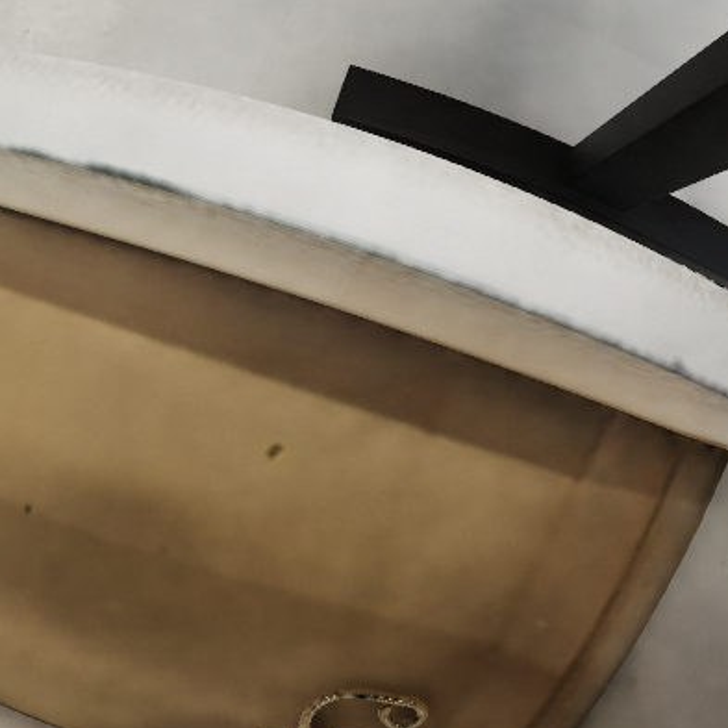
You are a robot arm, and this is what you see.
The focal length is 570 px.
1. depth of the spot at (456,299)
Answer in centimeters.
Relative to the camera, the spot at (456,299) sits at a depth of 6.3 centimeters.
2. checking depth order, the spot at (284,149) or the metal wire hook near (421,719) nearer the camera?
In the comparison between the spot at (284,149) and the metal wire hook near (421,719), the closer to the camera is the spot at (284,149).
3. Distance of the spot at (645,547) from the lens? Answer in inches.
The depth of the spot at (645,547) is 5.1 inches.
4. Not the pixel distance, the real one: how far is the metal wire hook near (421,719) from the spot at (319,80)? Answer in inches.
In the real scene, the metal wire hook near (421,719) and the spot at (319,80) are separated by 25.0 inches, point to point.
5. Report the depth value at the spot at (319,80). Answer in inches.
In camera coordinates, the spot at (319,80) has a depth of 23.9 inches.
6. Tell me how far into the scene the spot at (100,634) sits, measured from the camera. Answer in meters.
The camera sees the spot at (100,634) at a depth of 0.135 meters.
